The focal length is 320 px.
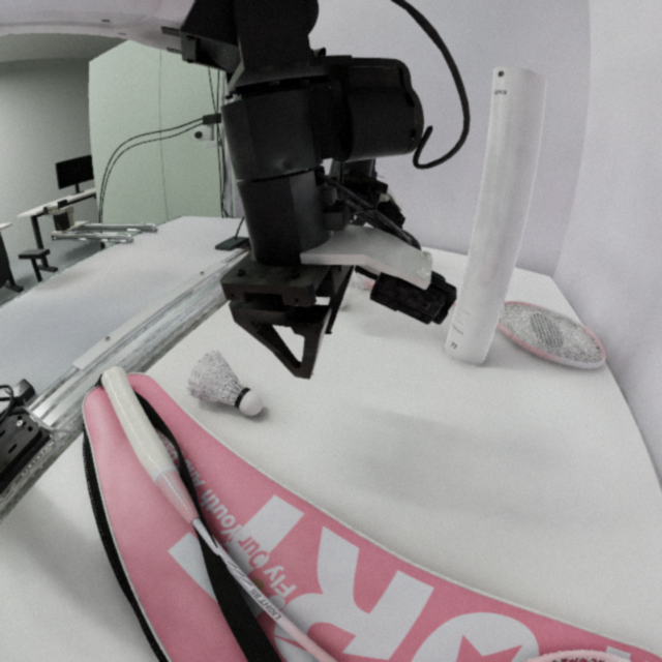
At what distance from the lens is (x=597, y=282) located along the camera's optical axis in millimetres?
533

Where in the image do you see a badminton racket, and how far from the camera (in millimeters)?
[117, 387], 278 millimeters

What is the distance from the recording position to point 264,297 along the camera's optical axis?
212 millimetres

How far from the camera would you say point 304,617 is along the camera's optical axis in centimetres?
15.0

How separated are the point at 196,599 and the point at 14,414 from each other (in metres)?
0.32

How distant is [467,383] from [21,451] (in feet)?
1.82

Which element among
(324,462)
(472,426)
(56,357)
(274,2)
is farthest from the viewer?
(56,357)

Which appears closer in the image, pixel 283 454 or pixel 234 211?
pixel 283 454

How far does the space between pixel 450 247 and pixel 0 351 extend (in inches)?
43.55

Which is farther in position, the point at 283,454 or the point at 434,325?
the point at 434,325

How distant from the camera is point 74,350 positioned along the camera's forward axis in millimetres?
394

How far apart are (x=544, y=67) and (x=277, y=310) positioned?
940mm

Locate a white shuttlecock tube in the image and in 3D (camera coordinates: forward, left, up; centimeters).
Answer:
[504,235], at (32.8, -20.2, 11.1)

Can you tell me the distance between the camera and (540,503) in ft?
0.80

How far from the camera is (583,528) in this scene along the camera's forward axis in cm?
20.9

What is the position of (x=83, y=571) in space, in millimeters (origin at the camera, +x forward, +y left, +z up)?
(161, 210, -204)

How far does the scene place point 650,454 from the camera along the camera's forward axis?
280mm

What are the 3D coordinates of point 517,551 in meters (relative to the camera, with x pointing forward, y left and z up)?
(0.204, -0.164, -0.194)

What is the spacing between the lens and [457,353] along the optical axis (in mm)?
432
